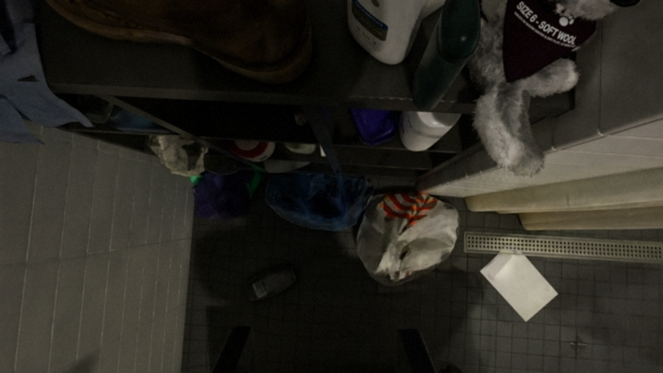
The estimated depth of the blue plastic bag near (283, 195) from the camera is 1083 mm.
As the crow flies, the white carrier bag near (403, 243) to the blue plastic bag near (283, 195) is 384 mm.
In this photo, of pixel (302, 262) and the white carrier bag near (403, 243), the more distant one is pixel (302, 262).
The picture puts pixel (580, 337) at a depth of 1198 mm.
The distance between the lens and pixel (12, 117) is 436 mm.
